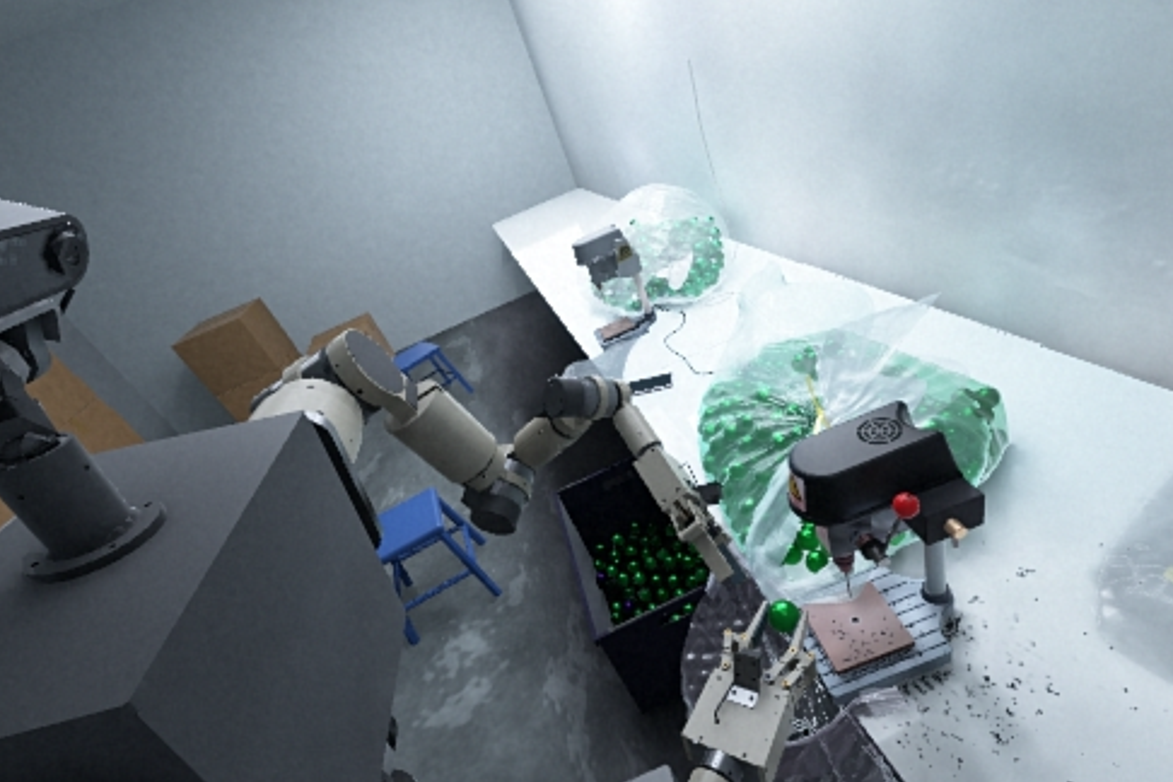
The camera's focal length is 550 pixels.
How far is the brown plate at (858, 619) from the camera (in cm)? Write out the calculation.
Actual size ≈ 11.0 cm
Opposite edges: (818, 642), (892, 613)
Size in the image = sqrt((892 - 818)^2 + (642 - 613)^2) = 79 px
Distance from the camera = focal length * actual size / size in the image = 550 * 11.0 / 79 = 76.6 cm
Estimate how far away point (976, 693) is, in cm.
68.2
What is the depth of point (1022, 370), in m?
1.120
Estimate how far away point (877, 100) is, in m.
1.279
